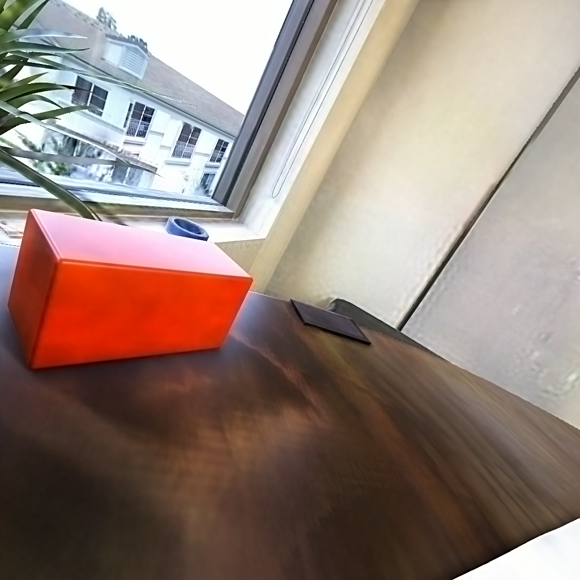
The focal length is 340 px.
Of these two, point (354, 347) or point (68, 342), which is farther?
point (354, 347)

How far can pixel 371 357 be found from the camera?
0.635ft

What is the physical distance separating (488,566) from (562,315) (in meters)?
1.445

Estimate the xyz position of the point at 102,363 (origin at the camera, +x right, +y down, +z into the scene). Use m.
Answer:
(-0.053, 0.021, 0.097)

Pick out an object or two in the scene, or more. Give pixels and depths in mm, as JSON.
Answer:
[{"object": "red block", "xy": [135, 275], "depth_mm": 88}, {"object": "green potted plant", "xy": [12, 95], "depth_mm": 370}]

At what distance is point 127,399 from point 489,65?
1.521 metres

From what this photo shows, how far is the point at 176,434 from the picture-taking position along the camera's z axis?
8.8 cm

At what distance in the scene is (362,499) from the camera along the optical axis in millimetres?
98

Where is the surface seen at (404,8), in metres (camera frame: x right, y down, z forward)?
(0.377, -0.926, 1.130)

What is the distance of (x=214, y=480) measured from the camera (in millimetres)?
82

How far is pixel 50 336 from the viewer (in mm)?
82

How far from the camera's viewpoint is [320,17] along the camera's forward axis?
994 mm

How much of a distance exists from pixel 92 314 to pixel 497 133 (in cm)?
145.8

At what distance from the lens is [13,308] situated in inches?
3.67

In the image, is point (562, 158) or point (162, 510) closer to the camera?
point (162, 510)

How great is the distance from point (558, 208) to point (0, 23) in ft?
4.756

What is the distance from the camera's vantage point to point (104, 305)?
0.087 m

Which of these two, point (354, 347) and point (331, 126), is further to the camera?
point (331, 126)
